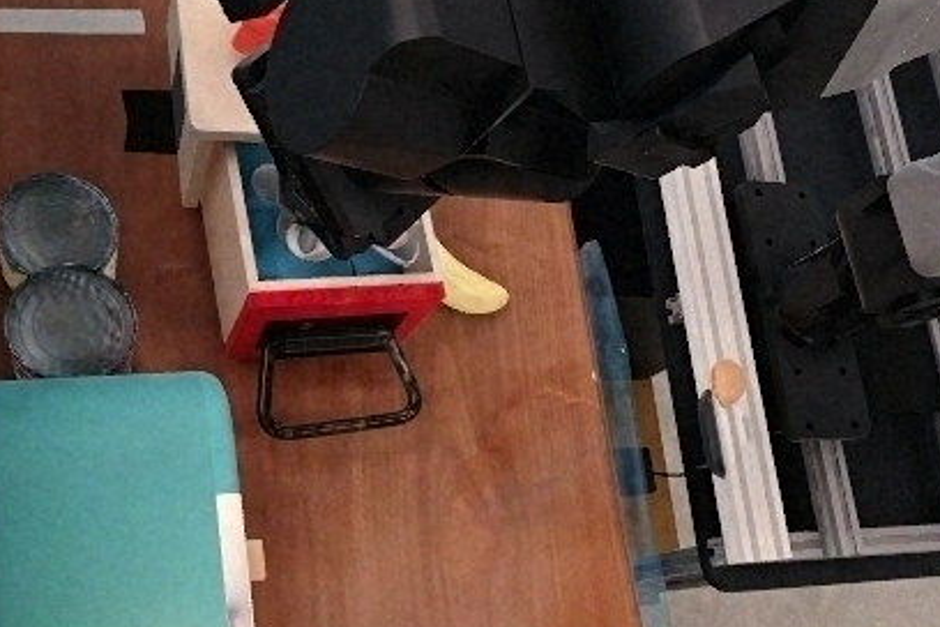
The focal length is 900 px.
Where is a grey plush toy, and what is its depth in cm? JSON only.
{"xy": [300, 236], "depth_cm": 47.8}
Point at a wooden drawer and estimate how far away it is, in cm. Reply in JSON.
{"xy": [300, 310], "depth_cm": 49.3}
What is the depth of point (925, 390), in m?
0.700
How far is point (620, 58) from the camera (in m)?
0.271
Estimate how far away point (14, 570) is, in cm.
35.3
